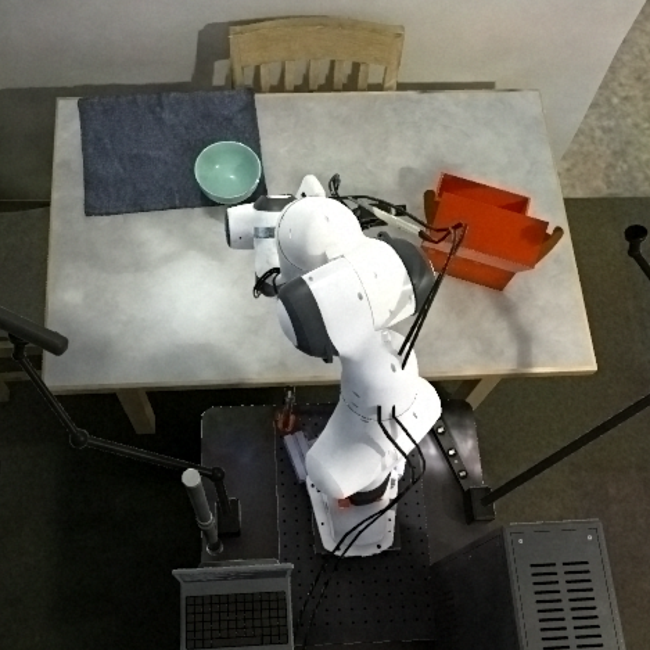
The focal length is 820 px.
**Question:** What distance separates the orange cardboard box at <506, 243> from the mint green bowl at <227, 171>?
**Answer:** Around 0.70 metres

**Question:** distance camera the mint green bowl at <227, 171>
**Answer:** Around 1.94 metres

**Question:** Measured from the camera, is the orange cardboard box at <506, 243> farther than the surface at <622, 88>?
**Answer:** No

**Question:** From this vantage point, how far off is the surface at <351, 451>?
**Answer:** Around 1.25 metres

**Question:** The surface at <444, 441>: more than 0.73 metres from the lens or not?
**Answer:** Yes

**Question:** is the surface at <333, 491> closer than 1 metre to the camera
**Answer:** No

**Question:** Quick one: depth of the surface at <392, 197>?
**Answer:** Around 1.96 metres

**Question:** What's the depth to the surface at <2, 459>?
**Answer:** Around 2.40 metres

